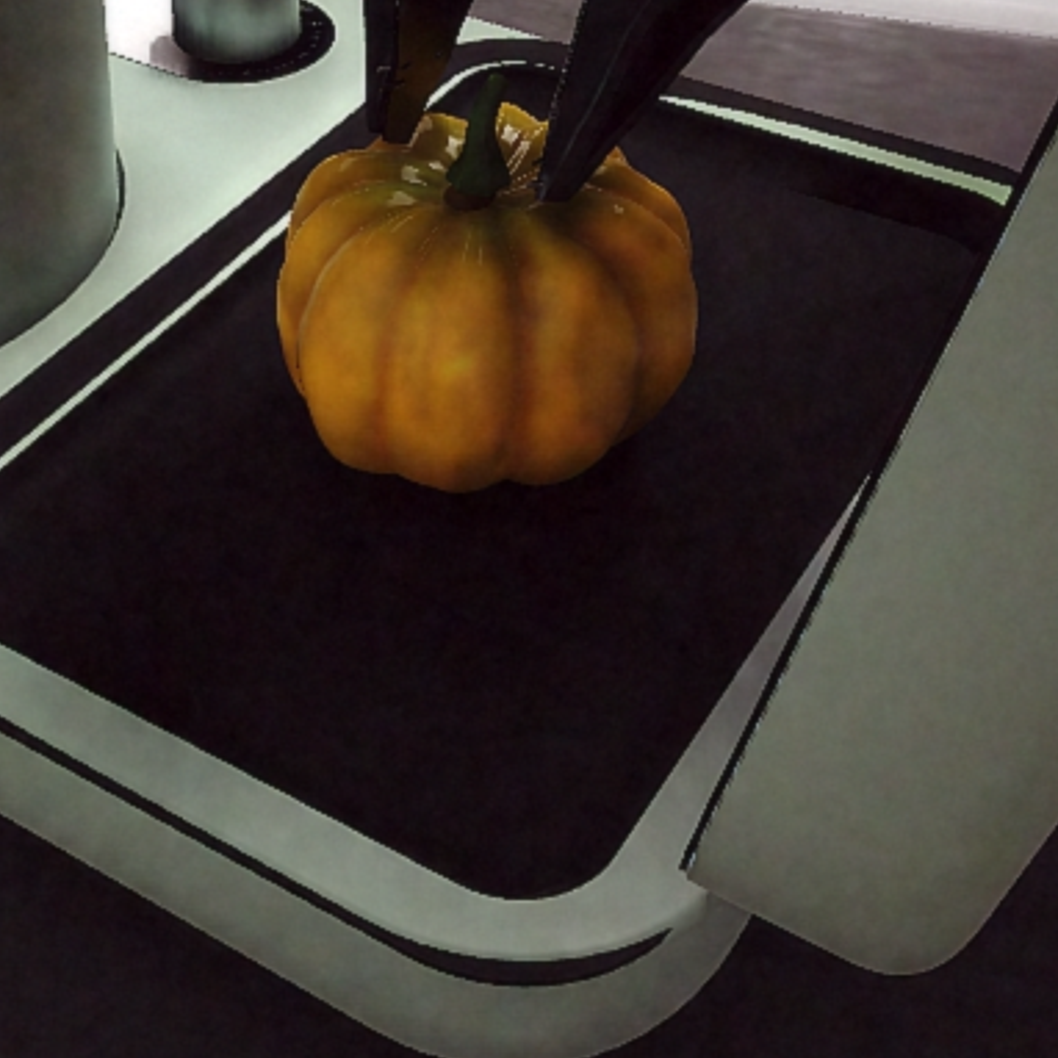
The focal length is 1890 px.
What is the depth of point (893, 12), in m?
0.618
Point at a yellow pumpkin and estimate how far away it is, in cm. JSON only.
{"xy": [438, 253], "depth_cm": 34.3}
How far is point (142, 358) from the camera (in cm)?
39.8
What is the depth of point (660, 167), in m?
0.463
